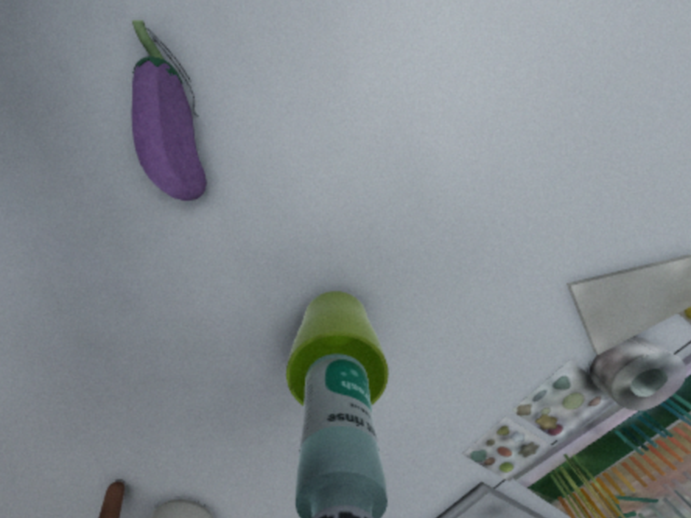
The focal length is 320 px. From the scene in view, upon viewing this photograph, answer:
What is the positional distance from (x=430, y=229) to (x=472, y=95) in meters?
0.10

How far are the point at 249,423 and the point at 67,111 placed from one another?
0.33 meters

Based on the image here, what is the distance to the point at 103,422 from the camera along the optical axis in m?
0.33

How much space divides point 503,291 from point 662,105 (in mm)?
178

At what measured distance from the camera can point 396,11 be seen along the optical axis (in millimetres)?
239

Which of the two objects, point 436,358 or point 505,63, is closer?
point 505,63

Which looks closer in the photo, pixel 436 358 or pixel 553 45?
pixel 553 45

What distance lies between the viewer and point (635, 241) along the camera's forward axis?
0.29m

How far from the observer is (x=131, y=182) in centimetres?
26.0

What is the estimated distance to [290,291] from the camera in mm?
292

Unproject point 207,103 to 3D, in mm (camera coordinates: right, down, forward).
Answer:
(-105, -115, 248)

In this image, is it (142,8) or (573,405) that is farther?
(573,405)

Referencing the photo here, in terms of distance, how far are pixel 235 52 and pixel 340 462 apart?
0.27 metres

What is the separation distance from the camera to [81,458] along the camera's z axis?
0.34 meters

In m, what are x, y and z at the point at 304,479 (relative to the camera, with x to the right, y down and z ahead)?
(-0.018, 0.095, 0.126)

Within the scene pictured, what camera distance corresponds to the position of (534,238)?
0.946ft

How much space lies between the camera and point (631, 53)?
0.25 meters
